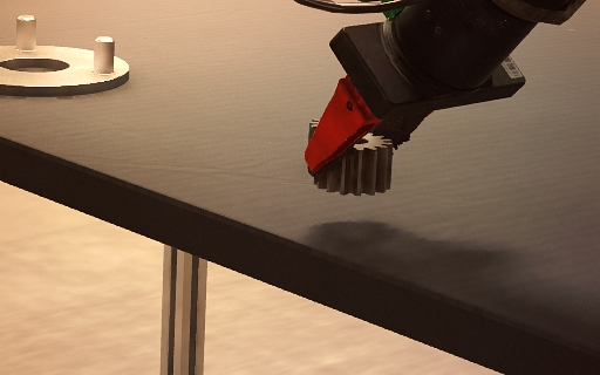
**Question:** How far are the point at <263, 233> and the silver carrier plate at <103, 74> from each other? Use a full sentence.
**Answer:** The distance from the point at <263, 233> to the silver carrier plate at <103, 74> is 35.3 centimetres.

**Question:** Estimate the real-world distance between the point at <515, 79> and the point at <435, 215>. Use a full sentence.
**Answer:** The distance from the point at <515, 79> to the point at <435, 215> is 10.8 centimetres.

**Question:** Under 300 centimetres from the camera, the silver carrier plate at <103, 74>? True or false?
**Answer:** true

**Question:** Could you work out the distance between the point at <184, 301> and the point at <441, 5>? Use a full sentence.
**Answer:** Measured point to point, the point at <184, 301> and the point at <441, 5> are 139.0 centimetres apart.

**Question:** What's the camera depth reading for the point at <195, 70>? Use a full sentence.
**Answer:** The point at <195, 70> is at a depth of 139.5 centimetres.

